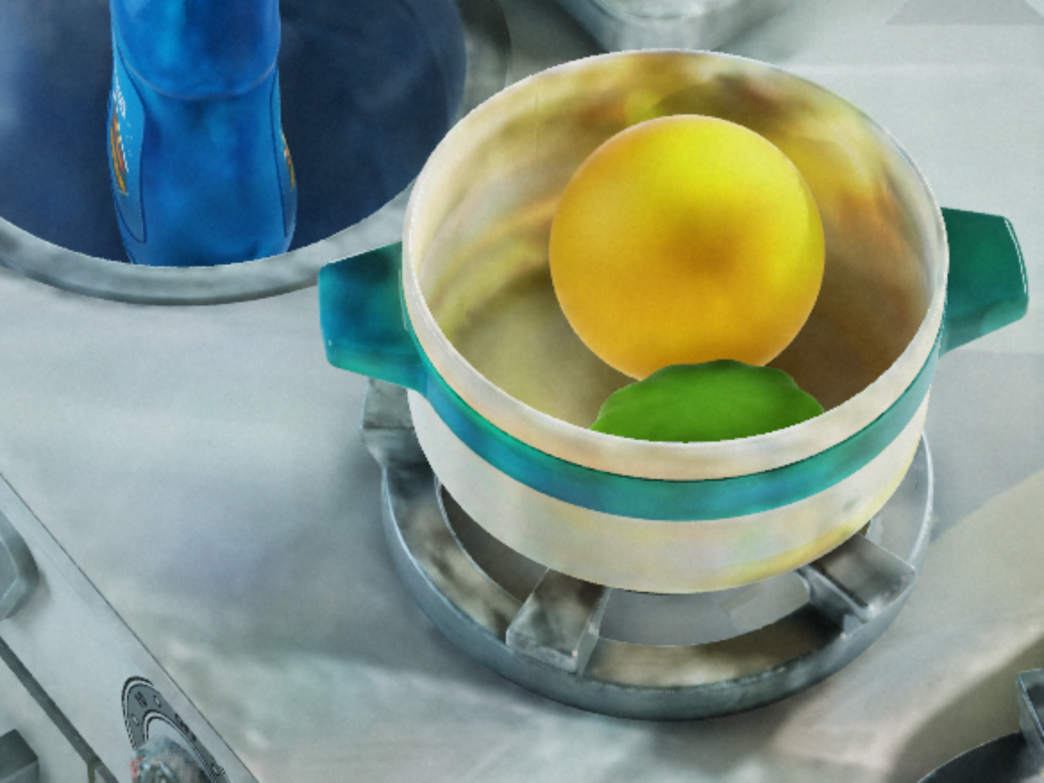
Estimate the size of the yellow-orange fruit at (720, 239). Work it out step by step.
Real size ≈ 6.3 cm
Edge pixels: (548, 260), (822, 228)
Size in pixels = √((822 - 548)² + (260 - 228)²) = 276 px
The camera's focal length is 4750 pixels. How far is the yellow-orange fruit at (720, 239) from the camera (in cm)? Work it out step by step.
Depth = focal length · real size / size in pixels = 4750 · 6.3 / 276 = 108.4 cm
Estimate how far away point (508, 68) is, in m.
1.220
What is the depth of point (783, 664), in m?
1.079
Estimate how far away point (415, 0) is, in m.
1.261
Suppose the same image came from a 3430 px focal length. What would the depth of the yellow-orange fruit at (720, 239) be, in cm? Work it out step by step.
Depth = focal length · real size / size in pixels = 3430 · 6.3 / 276 = 78.3 cm
